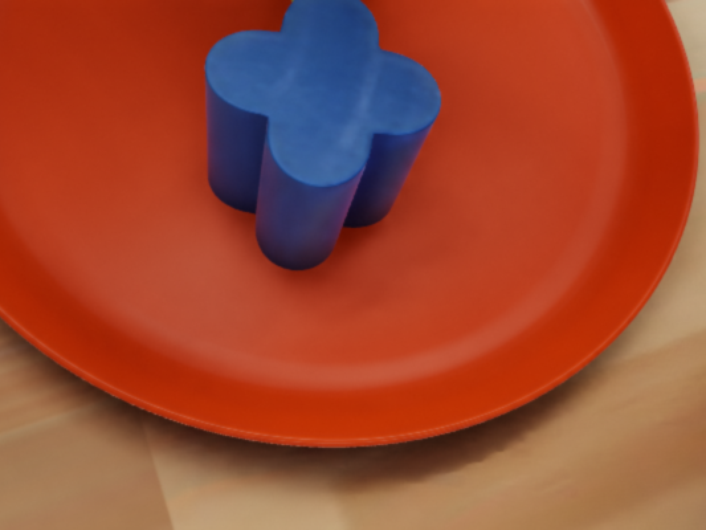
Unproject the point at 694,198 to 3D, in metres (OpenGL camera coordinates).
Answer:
(0.089, 0.017, -0.191)

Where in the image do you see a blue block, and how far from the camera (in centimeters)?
[325, 146], 12.6 centimeters

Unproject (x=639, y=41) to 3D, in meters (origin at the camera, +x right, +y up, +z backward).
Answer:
(0.076, 0.059, -0.194)

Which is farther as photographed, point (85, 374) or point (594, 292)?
point (594, 292)

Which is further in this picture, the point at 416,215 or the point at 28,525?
the point at 416,215

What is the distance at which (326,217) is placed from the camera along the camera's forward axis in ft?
0.446

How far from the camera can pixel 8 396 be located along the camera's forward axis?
0.142 metres

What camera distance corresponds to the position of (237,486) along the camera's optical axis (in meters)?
0.144

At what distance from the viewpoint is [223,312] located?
15.2cm

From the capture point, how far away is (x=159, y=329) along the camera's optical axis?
0.485 ft

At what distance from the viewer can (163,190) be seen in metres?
0.160

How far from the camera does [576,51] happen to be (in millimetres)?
197

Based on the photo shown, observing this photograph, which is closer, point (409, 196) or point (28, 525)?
point (28, 525)

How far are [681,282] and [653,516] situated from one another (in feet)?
0.188

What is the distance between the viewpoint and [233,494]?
0.143 m

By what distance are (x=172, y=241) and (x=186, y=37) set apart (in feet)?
0.180

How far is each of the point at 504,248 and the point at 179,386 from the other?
0.080 m
